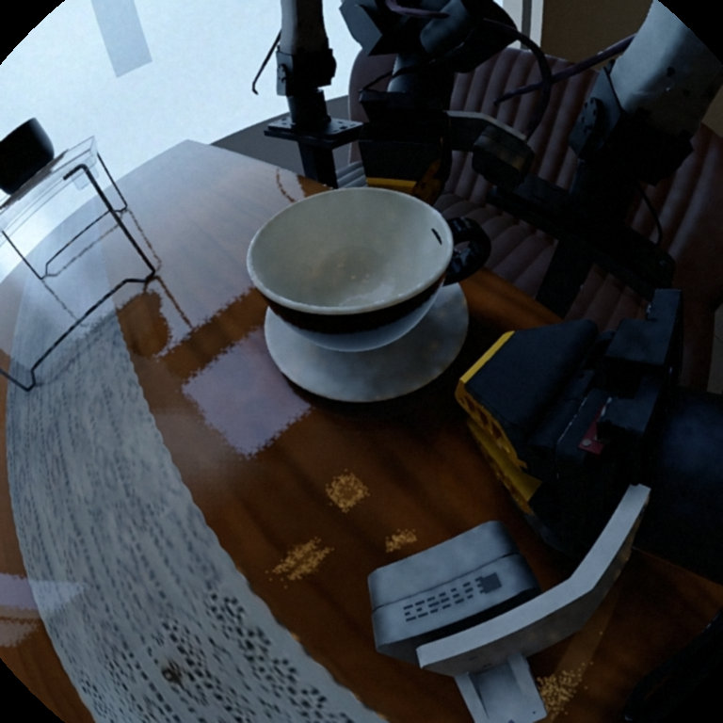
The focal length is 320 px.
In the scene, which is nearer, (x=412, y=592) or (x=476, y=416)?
(x=412, y=592)

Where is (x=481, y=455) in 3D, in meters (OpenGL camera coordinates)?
(0.063, -0.049, -0.156)

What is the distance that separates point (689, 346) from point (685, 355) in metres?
0.03

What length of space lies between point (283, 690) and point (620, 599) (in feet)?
0.59

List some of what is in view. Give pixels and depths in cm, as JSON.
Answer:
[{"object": "cup", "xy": [341, 273], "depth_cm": 21.0}, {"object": "clear acrylic stand", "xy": [72, 168], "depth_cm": 14.3}]

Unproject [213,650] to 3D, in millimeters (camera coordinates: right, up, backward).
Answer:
(-78, -151, -107)

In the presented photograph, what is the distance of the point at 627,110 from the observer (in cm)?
11.1

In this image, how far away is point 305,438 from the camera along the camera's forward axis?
17.1cm

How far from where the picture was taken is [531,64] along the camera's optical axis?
544 mm

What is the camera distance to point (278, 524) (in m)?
0.15

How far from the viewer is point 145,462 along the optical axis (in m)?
0.17

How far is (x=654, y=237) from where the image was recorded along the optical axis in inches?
20.45

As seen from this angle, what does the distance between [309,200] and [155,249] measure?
24.0 cm

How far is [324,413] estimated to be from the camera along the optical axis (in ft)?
0.58

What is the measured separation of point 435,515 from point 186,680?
17.2 centimetres

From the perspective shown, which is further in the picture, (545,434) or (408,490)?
(408,490)

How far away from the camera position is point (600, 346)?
100 mm
